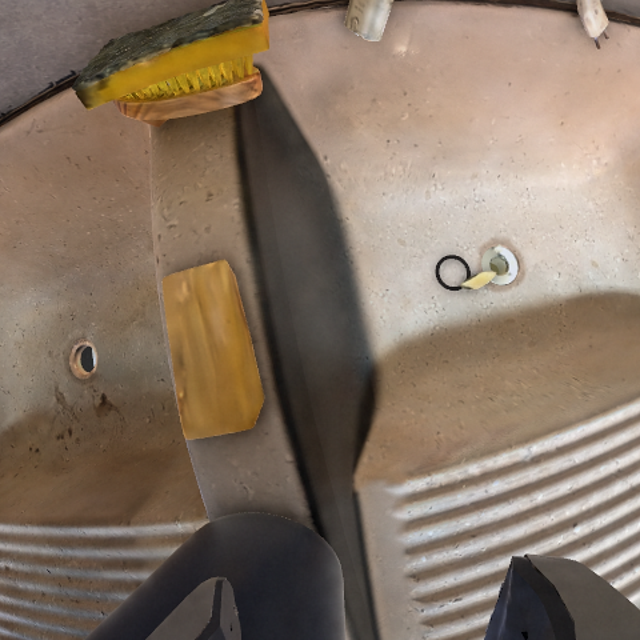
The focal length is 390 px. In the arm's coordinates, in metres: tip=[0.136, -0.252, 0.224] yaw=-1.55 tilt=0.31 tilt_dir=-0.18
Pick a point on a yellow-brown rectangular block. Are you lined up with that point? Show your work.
Yellow-brown rectangular block: at (224, 344)
Going straight down, the gripper lands at: (351, 422)
Gap right in the picture: about -0.072 m
Gap up in the picture: about 0.066 m
Picture right, in the arm's axes = (cos(yaw), sin(yaw)) = (cos(-1.55), sin(-1.55)) = (0.021, -1.000)
Picture up, in the arm's axes = (-sin(yaw), cos(yaw)) = (1.000, 0.021)
Move = gap right * picture right + gap up * picture up = -0.072 * (0.021, -1.000) + 0.066 * (1.000, 0.021) = (0.064, 0.073) m
Target = tip + move = (0.136, -0.252) + (0.064, 0.073) = (0.200, -0.179) m
Length of the move = sqrt(0.064^2 + 0.073^2) = 0.097 m
Lined up (within 0.02 m)? 0.097 >= 0.02, so no
